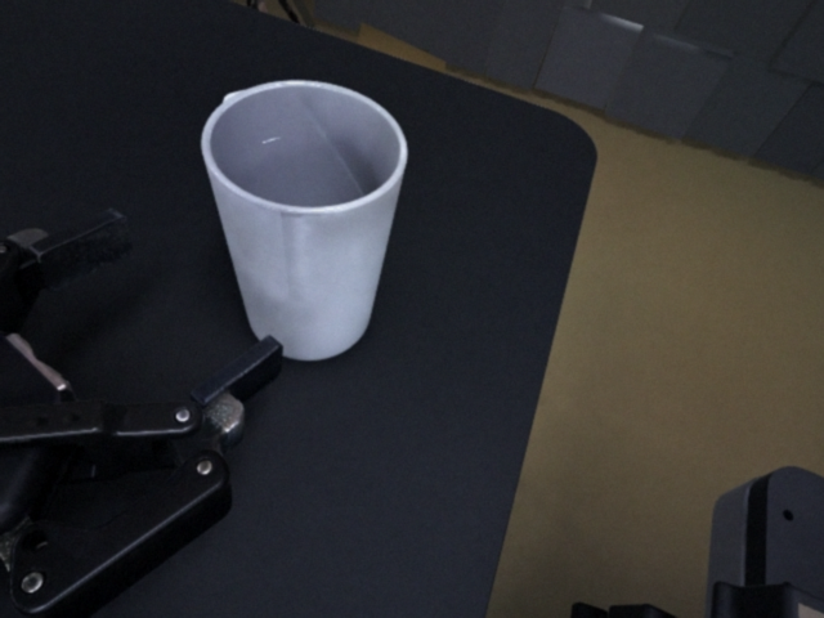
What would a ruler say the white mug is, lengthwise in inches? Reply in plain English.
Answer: The estimated length of the white mug is 5.4 in.
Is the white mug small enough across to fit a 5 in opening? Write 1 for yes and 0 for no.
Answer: 1
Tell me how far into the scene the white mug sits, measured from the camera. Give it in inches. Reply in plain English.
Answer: The camera sees the white mug at a depth of 11.1 in.
